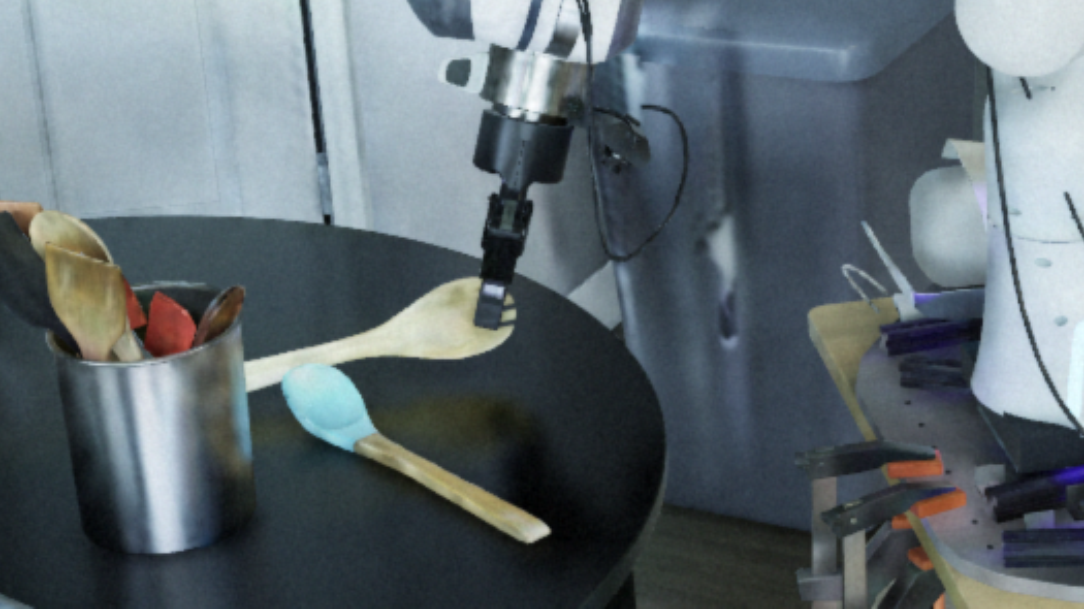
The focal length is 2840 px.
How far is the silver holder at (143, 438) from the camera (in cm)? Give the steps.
True size ≈ 13.2 cm
Edge pixels: (68, 446), (249, 425)
Apparent size = √((249 - 68)² + (446 - 425)²) = 182 px
Depth = focal length × true size / apparent size = 2840 × 13.2 / 182 = 206.0 cm
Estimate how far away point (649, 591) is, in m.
3.466
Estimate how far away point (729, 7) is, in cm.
337.4
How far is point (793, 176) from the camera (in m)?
3.364
